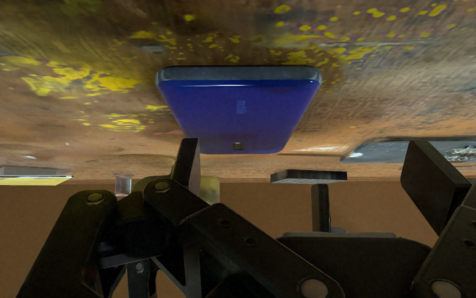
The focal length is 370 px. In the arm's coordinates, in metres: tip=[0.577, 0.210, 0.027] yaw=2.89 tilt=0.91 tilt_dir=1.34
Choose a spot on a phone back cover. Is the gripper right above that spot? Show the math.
Phone back cover: at (252, 108)
Spot straight below the gripper: (295, 89)
Offset right in the picture ~ -0.018 m
Offset up in the picture ~ -0.028 m
Picture right, in the arm's axes = (cos(yaw), sin(yaw)) = (cos(2.89), sin(2.89)) = (-0.969, 0.249)
Picture up, in the arm's axes = (-sin(yaw), cos(yaw)) = (-0.249, -0.969)
Move = offset right * picture right + offset up * picture up = -0.018 * (-0.969, 0.249) + (-0.028) * (-0.249, -0.969) = (0.024, 0.023) m
Target = tip + move = (0.577, 0.210) + (0.024, 0.023) = (0.601, 0.233) m
Length of the move = sqrt(0.024**2 + 0.023**2) = 0.033 m
Lined up (within 0.02 m)? 0.033 >= 0.02, so no
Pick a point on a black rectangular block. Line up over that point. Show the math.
Black rectangular block: at (323, 178)
Spot straight below the gripper: (295, 89)
Offset right in the picture ~ 0.091 m
Offset up in the picture ~ -0.328 m
Picture right, in the arm's axes = (cos(yaw), sin(yaw)) = (cos(2.89), sin(2.89)) = (-0.969, 0.249)
Picture up, in the arm's axes = (-sin(yaw), cos(yaw)) = (-0.249, -0.969)
Move = offset right * picture right + offset up * picture up = 0.091 * (-0.969, 0.249) + (-0.328) * (-0.249, -0.969) = (-0.007, 0.340) m
Target = tip + move = (0.577, 0.210) + (-0.007, 0.340) = (0.570, 0.550) m
Length of the move = sqrt((-0.007)**2 + 0.340**2) = 0.340 m
Already lined up (within 0.02 m)? 0.340 >= 0.02, so no
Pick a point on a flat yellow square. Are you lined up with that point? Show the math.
Flat yellow square: at (38, 177)
Spot straight below the gripper: (295, 89)
Offset right in the picture ~ -0.271 m
Offset up in the picture ~ -0.288 m
Picture right, in the arm's axes = (cos(yaw), sin(yaw)) = (cos(2.89), sin(2.89)) = (-0.969, 0.249)
Picture up, in the arm's axes = (-sin(yaw), cos(yaw)) = (-0.249, -0.969)
Move = offset right * picture right + offset up * picture up = -0.271 * (-0.969, 0.249) + (-0.288) * (-0.249, -0.969) = (0.334, 0.212) m
Target = tip + move = (0.577, 0.210) + (0.334, 0.212) = (0.911, 0.422) m
Length of the move = sqrt(0.334**2 + 0.212**2) = 0.396 m
Lined up (within 0.02 m)? 0.396 >= 0.02, so no
